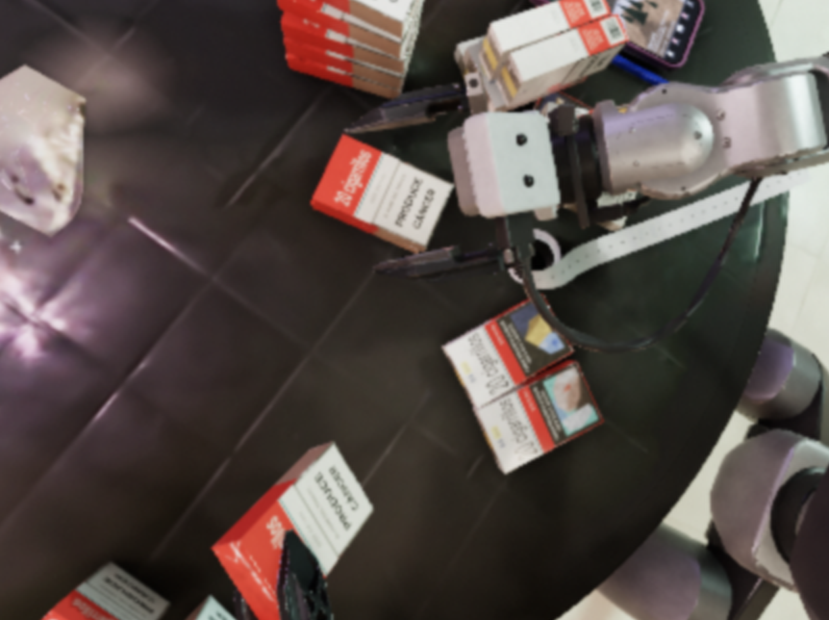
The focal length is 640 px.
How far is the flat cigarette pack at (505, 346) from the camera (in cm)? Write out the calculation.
Actual span ≈ 5.5 cm
Edges: (491, 320), (524, 380)
Span in pixels = sqrt((524 - 491)^2 + (380 - 320)^2) = 68 px
Depth = focal length * actual span / span in pixels = 640 * 5.5 / 68 = 51.8 cm
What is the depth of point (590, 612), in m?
1.26
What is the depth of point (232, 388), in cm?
48.7
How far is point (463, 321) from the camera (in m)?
0.53
